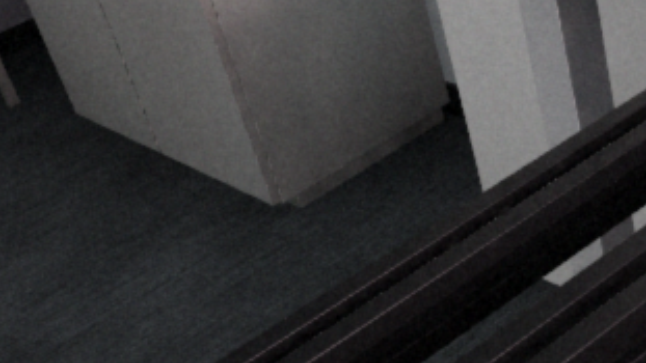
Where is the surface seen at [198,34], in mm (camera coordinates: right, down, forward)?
(-214, -255, 1927)

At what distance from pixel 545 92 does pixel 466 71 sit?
674mm

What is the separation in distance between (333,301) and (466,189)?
1609 millimetres

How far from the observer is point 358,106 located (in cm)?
209.5

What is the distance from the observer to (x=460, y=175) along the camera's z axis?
2039 mm

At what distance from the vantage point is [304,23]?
198.0 centimetres

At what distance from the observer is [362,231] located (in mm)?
1963

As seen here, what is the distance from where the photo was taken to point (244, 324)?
5.943 feet

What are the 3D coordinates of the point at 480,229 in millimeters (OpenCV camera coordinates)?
(60, 18, 412)

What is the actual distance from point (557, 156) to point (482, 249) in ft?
0.215

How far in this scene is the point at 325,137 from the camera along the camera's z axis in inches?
81.41

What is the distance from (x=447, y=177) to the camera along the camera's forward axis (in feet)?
6.712

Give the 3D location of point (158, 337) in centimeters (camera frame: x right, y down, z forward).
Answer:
(-27.3, 26.0, 185.3)

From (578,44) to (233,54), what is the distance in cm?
110.8

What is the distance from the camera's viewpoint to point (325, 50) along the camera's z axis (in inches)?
79.54

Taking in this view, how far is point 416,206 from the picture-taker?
1.985 m
